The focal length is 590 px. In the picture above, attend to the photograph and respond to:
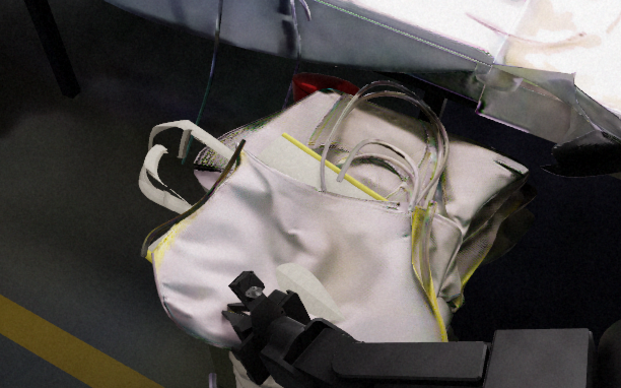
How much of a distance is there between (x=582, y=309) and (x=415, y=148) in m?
0.773

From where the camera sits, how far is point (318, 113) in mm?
1022

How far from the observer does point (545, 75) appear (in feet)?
2.976

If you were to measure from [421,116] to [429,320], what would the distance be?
22.88 inches

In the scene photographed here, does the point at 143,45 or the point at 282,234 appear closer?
the point at 282,234

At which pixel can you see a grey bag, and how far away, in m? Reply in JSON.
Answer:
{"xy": [148, 188], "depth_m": 1.016}

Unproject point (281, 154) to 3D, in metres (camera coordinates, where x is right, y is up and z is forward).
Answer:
(-0.046, 0.061, 0.944)

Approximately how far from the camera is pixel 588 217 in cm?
164.3

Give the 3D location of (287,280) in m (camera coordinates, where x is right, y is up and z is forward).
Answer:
(-0.031, -0.119, 0.798)

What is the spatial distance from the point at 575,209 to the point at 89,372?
1.344 m

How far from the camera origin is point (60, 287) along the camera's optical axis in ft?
4.717

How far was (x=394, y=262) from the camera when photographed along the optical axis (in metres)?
0.797

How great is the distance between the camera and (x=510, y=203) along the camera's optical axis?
3.344ft

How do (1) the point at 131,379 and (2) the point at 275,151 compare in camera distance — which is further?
(1) the point at 131,379

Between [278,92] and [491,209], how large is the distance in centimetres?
108.2

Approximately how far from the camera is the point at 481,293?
58.32 inches

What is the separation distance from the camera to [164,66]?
1.951 m

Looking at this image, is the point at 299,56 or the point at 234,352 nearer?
the point at 234,352
